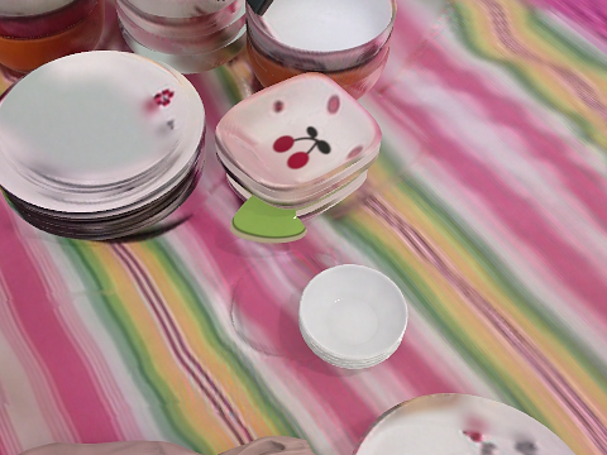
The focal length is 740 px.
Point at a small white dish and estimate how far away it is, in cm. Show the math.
Position in the image: (340, 320)
Endpoints: (299, 312), (407, 312)
Size in the image = 407 - 299 = 108 px
Real size ~ 7.8 cm
Distance = focal length * real size / size in the image = 740 * 7.8 / 108 = 53.4 cm
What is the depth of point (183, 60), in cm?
67.5
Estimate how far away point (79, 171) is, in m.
0.58
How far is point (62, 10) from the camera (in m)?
0.65
